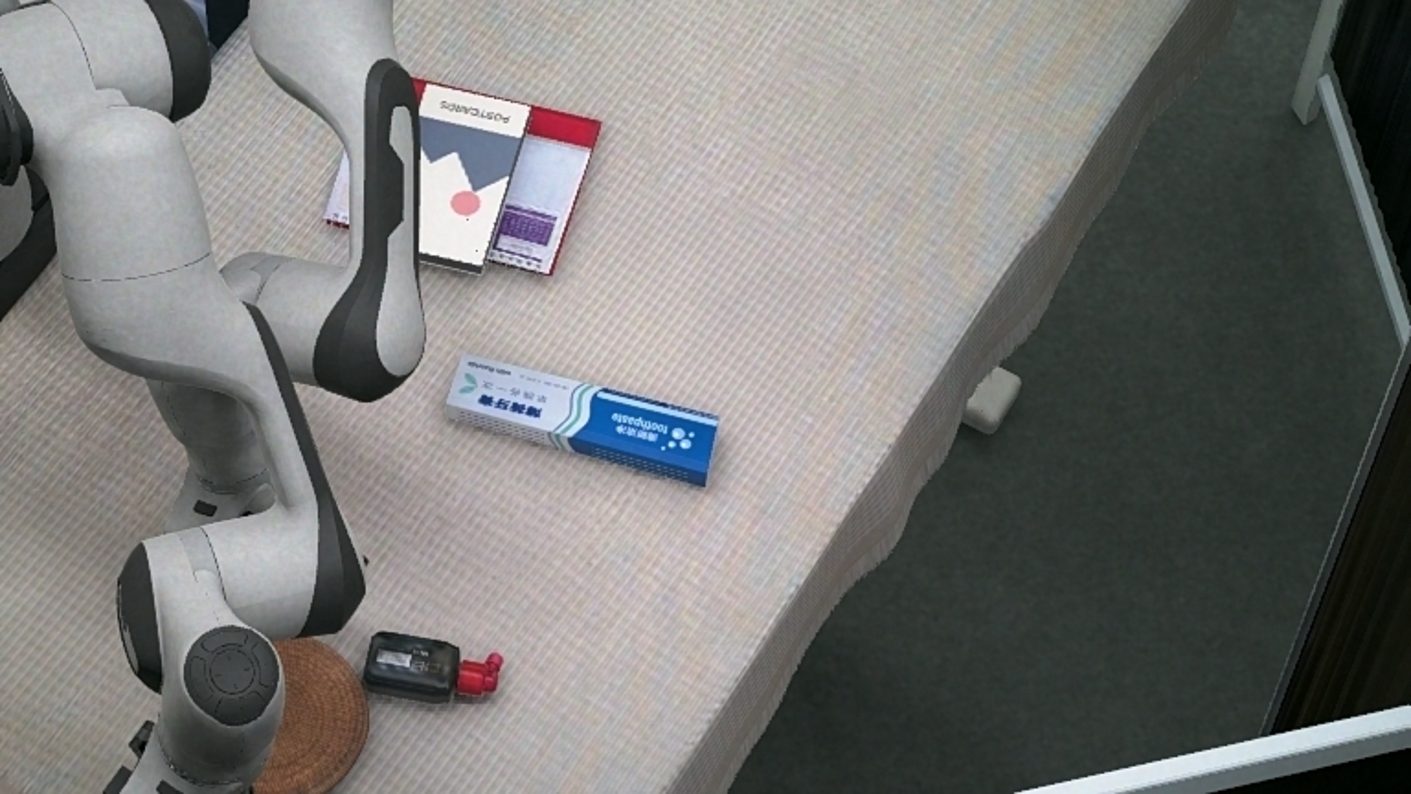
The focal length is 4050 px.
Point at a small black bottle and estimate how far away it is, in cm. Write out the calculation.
Location: (394, 658)
Edge pixels: (365, 660), (458, 676)
Size in pixels = √((458 - 365)² + (676 - 660)²) = 94 px
True size ≈ 7.7 cm
Depth = focal length · true size / size in pixels = 4050 · 7.7 / 94 = 331.8 cm
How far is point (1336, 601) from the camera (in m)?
3.164
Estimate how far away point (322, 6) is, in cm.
309.9
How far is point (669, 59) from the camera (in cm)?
362.8
